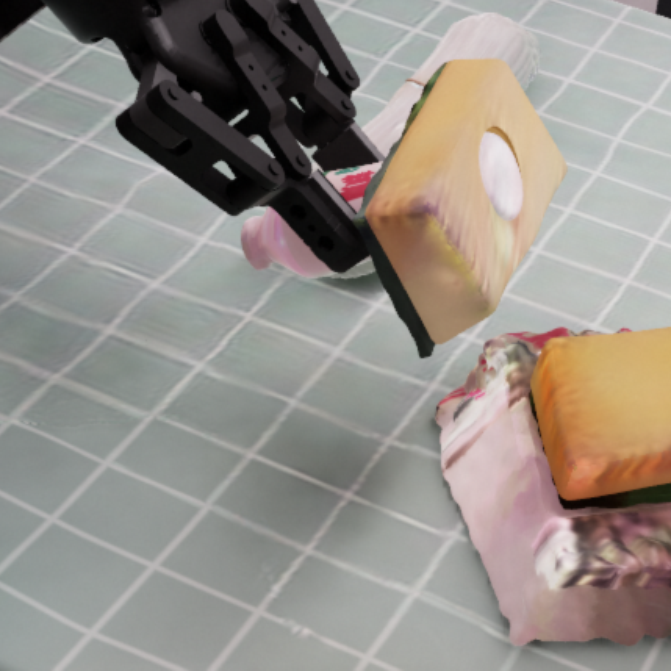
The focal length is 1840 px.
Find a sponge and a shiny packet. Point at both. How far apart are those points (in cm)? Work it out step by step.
Sponge: pixel (409, 235), depth ≈ 65.2 cm
Shiny packet: pixel (507, 490), depth ≈ 74.4 cm
Difference across the image ≈ 10.9 cm
Depth difference = 74.4 - 65.2 = 9.2 cm
Straight-line distance = √(difference across the image² + depth difference²) = √(10.9² + 9.2²) = 14.3 cm
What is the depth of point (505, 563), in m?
0.726
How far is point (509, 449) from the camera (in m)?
0.755
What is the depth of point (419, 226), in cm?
64.8
